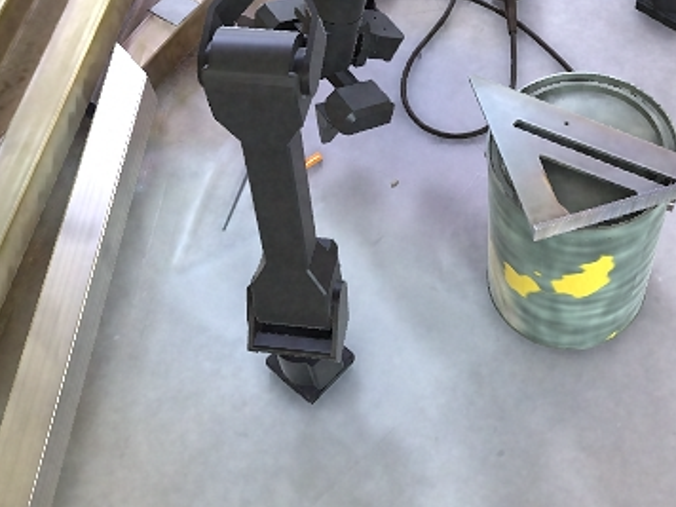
Operator: Work out how far point (249, 21) is from the camera's viewpoint. (Unit: mm) Digits only.
Robot: 1265
Operator: Looking at this photo, what's the depth of the metal speed square at (547, 215)? (Unit: mm) Digits only.
Robot: 822
Operator: Range to point (621, 228)? (Unit: mm) Digits only.
Robot: 830
Operator: If you stretched a string from the metal speed square at (547, 215) straight to point (526, 437), how long would it be? (Unit: mm) Digits only.
Robot: 265
Operator: Measure how far point (621, 228) and point (270, 405) are from each other. (Unit: mm) Digits only.
Robot: 400
Operator: Depth of point (270, 405) from the viewer? (Unit: mm) Digits only.
Robot: 1040
Operator: dist point (175, 437) to point (515, 308)? (Unit: mm) Digits only.
Robot: 352
